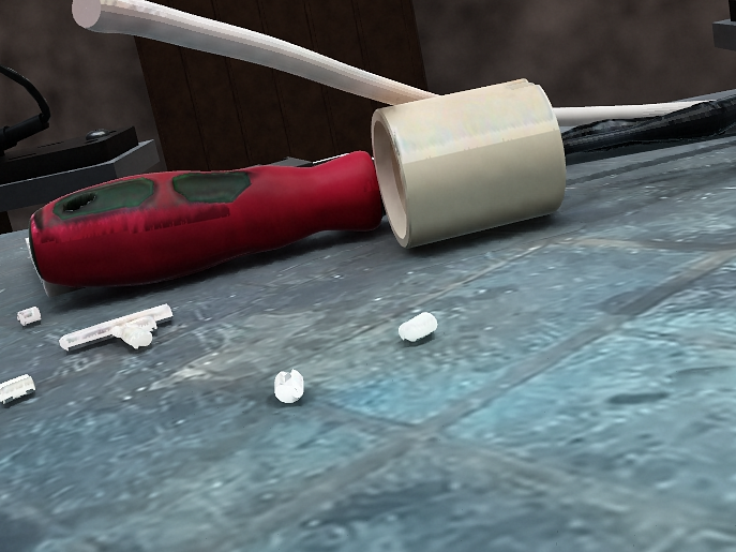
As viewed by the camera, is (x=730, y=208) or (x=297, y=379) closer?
(x=297, y=379)

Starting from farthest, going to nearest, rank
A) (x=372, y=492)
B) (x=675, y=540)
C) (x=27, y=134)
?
1. (x=27, y=134)
2. (x=372, y=492)
3. (x=675, y=540)

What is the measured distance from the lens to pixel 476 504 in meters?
0.12

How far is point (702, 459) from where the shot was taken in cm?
12.5

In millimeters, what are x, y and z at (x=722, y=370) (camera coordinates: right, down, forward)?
(51, 14, 149)

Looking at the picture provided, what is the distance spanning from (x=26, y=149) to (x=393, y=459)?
0.44 metres

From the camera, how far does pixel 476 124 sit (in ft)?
0.78

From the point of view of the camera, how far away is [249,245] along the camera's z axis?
269mm

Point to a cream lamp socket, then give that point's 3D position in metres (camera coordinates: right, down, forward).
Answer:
(449, 146), at (0.019, -0.030, 0.236)

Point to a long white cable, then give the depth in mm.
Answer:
[141, 16], 160 mm

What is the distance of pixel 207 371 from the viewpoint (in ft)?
0.63

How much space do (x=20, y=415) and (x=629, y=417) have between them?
114mm

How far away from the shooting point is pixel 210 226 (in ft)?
0.86

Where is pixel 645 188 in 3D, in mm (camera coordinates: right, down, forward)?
(72, -23, 267)

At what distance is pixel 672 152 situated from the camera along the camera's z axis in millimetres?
304

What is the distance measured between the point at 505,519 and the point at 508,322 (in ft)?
0.23

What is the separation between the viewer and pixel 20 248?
0.38 metres

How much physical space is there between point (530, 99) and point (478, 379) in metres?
0.10

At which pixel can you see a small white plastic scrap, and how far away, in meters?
(163, 312), 0.230 meters

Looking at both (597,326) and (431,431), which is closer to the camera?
(431,431)
